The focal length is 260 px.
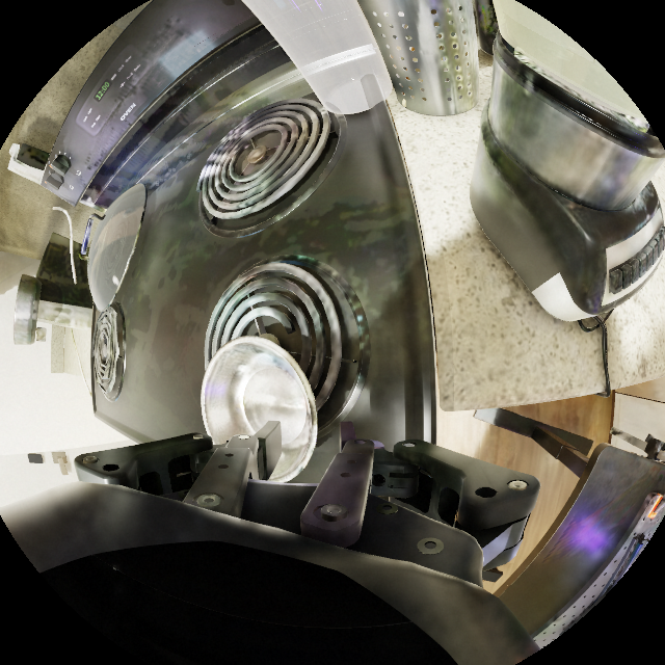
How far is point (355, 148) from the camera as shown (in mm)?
216

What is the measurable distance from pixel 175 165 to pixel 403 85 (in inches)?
16.81

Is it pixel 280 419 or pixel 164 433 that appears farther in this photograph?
pixel 164 433

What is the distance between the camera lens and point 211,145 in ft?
1.065

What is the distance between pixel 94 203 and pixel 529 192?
90.9cm

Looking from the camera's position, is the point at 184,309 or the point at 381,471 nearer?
the point at 381,471

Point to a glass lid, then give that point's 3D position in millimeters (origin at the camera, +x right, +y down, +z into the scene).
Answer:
[124, 222], at (-389, -205, 349)

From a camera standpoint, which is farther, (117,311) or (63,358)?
(63,358)

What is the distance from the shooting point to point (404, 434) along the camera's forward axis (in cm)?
17.9

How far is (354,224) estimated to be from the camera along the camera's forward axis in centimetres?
21.0

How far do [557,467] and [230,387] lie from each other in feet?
4.485

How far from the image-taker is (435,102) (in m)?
0.207

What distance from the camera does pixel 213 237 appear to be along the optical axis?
284 mm

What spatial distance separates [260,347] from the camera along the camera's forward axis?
0.643 ft

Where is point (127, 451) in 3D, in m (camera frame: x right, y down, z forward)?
(-0.069, 0.040, 0.062)

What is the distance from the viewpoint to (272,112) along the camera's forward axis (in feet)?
0.853

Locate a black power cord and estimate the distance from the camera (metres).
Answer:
(607, 395), 0.144 metres

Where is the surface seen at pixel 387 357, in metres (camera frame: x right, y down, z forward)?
(0.040, 0.019, 0.190)

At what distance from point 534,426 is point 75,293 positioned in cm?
173.2
